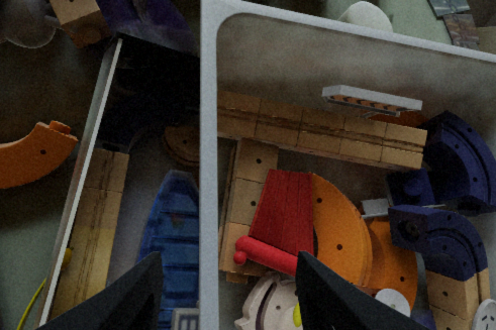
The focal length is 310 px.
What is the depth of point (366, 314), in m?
0.066
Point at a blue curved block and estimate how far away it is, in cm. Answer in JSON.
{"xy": [460, 163], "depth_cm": 26.7}
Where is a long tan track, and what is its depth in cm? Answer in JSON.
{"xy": [246, 117], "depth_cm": 25.0}
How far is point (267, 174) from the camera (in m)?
0.249
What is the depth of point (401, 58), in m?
0.240
